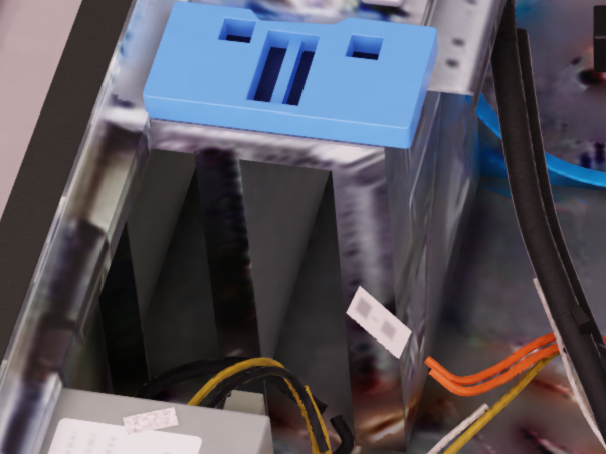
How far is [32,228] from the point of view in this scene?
1.232 metres

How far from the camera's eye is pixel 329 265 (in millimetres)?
1432

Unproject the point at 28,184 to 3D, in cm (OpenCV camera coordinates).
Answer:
(-8.7, -1.4, 124.5)

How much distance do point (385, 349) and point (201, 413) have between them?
15.0 cm

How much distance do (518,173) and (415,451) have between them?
116 millimetres

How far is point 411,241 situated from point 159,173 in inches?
4.95

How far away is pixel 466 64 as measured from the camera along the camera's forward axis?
129.8cm

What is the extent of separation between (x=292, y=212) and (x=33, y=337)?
0.711 feet

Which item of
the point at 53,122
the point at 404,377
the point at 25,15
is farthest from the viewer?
the point at 25,15

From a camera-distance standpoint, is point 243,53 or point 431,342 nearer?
point 243,53

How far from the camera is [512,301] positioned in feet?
4.643

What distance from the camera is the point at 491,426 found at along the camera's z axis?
1.377 meters

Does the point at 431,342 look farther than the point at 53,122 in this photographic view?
Yes

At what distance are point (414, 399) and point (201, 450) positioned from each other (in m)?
0.202

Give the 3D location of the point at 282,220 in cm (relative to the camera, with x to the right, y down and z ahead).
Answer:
(-0.7, -0.2, 139.1)

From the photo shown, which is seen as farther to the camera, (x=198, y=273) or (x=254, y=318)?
(x=198, y=273)

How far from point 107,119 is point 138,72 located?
0.022m

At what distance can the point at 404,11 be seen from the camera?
1.297m

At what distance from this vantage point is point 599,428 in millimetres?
1304

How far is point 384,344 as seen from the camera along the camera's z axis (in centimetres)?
128.9

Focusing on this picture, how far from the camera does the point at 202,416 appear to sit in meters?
1.194

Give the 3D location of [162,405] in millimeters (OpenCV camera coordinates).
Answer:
(-43, 54, 1198)

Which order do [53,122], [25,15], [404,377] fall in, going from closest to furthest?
[53,122], [404,377], [25,15]
